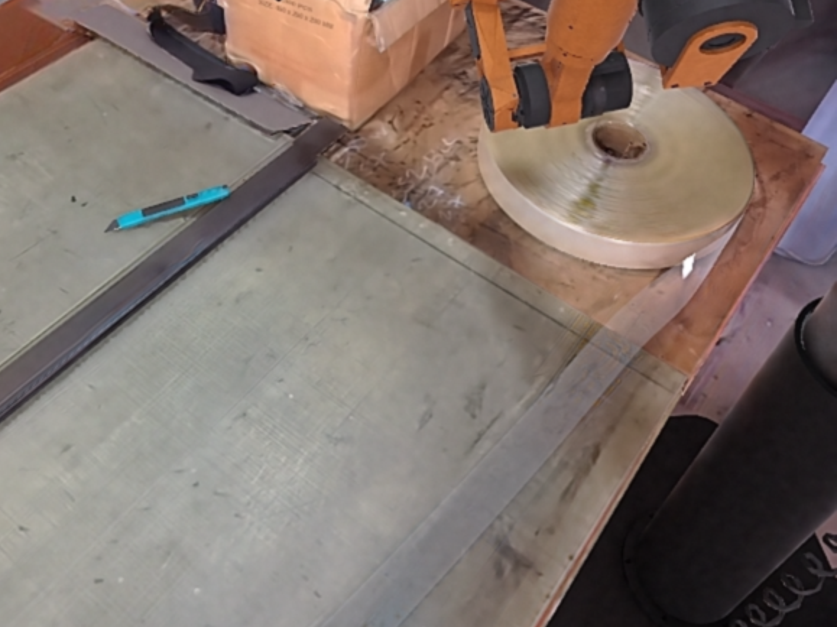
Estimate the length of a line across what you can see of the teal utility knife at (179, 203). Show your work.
Real span ≈ 16.3 cm
Edge pixels: (107, 226), (228, 189)
Apparent span = √((228 - 107)² + (226 - 189)²) = 127 px
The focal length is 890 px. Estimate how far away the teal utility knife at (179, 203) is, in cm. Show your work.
Depth = focal length · real span / apparent span = 890 · 16.3 / 127 = 114.2 cm
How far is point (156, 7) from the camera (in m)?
1.512
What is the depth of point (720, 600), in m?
1.209
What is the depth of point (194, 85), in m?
1.346
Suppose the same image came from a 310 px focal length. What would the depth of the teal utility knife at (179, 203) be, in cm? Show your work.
Depth = focal length · real span / apparent span = 310 · 16.3 / 127 = 39.8 cm
